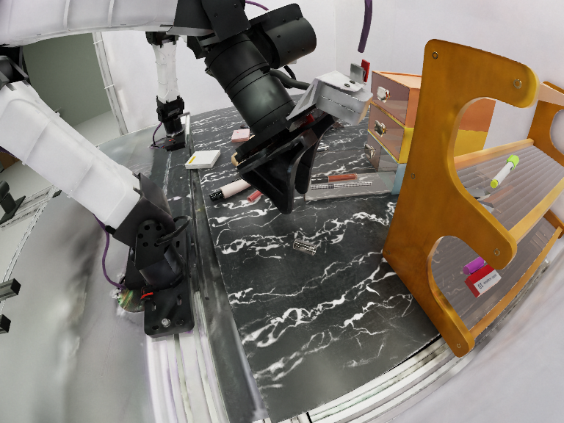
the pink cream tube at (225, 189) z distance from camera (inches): 19.3
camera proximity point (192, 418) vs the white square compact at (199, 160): point (192, 418)
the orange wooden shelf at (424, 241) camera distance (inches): 10.3
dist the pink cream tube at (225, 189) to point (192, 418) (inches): 15.9
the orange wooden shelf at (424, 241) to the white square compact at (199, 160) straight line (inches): 21.8
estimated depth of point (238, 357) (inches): 10.7
